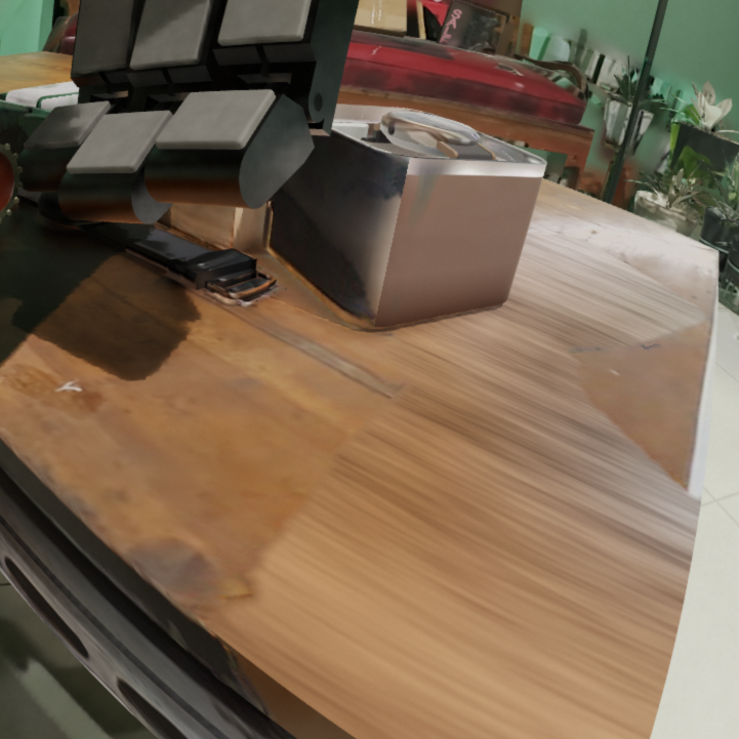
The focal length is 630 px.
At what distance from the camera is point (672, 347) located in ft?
0.891

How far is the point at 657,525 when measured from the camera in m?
0.166

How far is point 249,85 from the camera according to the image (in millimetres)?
159

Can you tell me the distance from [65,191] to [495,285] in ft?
0.560

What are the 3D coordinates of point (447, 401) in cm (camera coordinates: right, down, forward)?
(2.5, 1.0, 20.1)

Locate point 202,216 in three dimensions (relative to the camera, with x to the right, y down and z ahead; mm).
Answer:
(-74, -68, 266)

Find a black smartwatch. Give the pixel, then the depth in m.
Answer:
(230, 261), 0.243 m

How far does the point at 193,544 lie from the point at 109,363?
0.255 feet

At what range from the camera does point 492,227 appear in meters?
0.235

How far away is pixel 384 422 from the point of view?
0.185 meters

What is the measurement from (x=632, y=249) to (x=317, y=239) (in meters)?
0.257

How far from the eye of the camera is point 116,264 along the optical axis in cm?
24.1

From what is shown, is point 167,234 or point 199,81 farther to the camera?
point 167,234

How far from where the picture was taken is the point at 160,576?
124mm

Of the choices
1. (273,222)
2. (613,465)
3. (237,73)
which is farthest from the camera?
(273,222)

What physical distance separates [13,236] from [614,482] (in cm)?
26.5

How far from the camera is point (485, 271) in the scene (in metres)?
0.247

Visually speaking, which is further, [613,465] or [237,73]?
[613,465]

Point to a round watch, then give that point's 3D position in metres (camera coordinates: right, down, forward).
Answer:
[408, 126], at (0.015, -0.093, 0.228)
